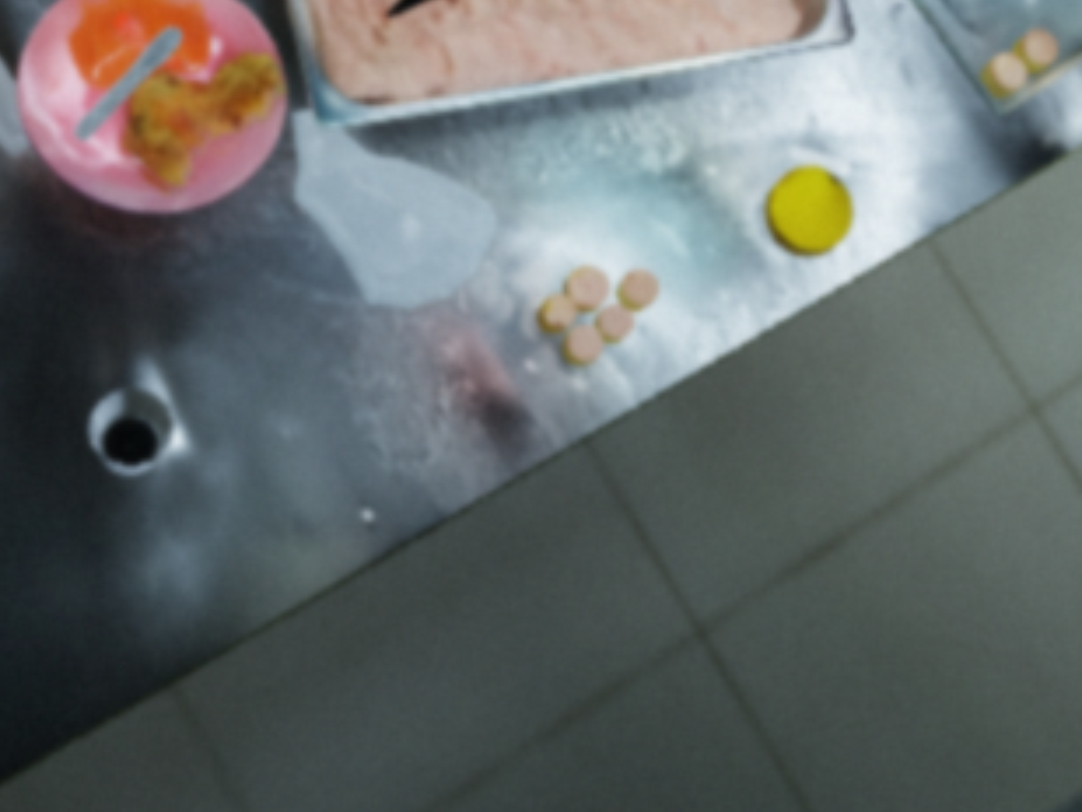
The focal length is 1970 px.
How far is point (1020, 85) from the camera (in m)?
2.015
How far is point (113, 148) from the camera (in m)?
1.738
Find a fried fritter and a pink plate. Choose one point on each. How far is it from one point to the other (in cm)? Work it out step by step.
Fried fritter: pixel (183, 110), depth ≈ 173.8 cm
Pink plate: pixel (110, 176), depth ≈ 171.5 cm
Gap in the image plane ≈ 8.2 cm
Depth gap = 173.8 − 171.5 = 2.3 cm
Distance = √(gap in the image plane² + depth gap²) = √(8.2² + 2.3²) = 8.5 cm
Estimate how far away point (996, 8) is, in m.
2.072
